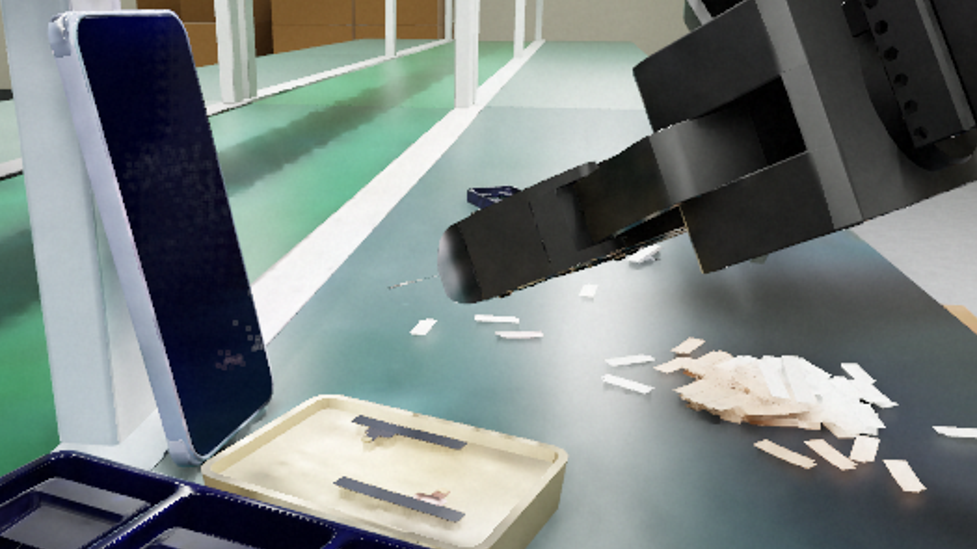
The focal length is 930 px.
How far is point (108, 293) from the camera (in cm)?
33.0
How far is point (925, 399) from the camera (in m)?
0.39
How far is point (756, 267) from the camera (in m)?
0.58
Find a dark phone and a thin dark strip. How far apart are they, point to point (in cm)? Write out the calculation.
Dark phone: at (170, 187), depth ≈ 32.3 cm
Thin dark strip: at (388, 428), depth ≈ 31.9 cm
Difference in the image plane ≈ 11.3 cm
Depth difference = 32.3 − 31.9 = 0.4 cm
Straight-line distance = √(difference in the image plane² + depth difference²) = √(11.3² + 0.4²) = 11.3 cm
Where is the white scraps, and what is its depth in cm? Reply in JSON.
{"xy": [845, 428], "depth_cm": 35.7}
